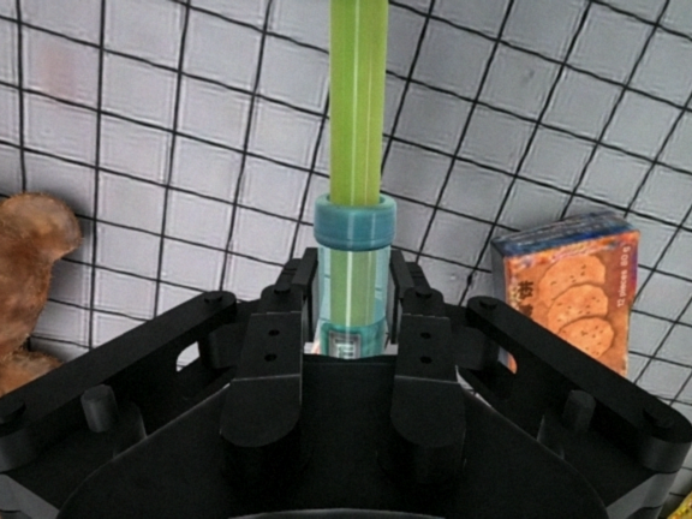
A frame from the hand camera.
the green toy pump at pixel column 357, row 239 vs point column 528, row 288, which is further away
Tell me briefly.
Answer: Point column 528, row 288 is more distant.
What is the distance between the camera and point column 278, row 490? Tell me briefly.
Answer: About 59 mm.
What distance is point column 55, row 451 from the camera at? Tell me briefly.
Answer: Close to 75 mm.
camera distance: point column 103, row 467 less than point column 548, row 362? Reply YES or NO.
Answer: YES.
What's the z-distance of point column 601, row 303 from the camera? Tell me briefly.
Answer: 262 mm.
In the actual world, the green toy pump at pixel column 357, row 239 is how far from point column 601, row 303? Tell me briefly.
Answer: Straight line: 229 mm.
How much distance separates the camera from point column 3, row 415? Tell me briefly.
Answer: 71 mm.
